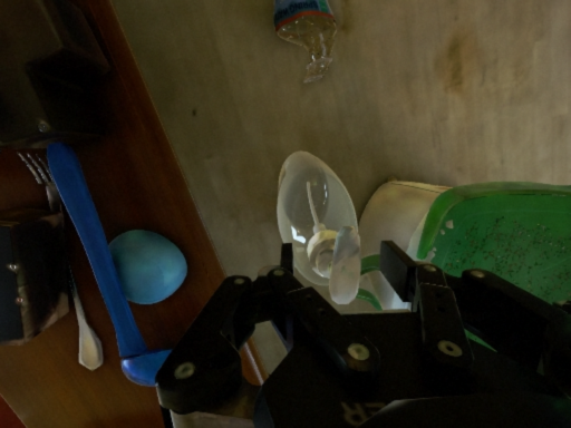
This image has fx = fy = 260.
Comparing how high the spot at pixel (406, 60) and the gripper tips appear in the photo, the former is higher.
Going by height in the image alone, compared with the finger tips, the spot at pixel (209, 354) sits lower.
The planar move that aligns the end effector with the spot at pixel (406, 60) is 127 millimeters right and 174 millimeters up.
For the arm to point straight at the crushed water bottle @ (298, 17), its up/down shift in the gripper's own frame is 200 millimeters up.
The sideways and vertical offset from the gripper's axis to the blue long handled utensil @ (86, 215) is 181 millimeters left and 20 millimeters up.
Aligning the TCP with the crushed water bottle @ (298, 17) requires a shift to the left.
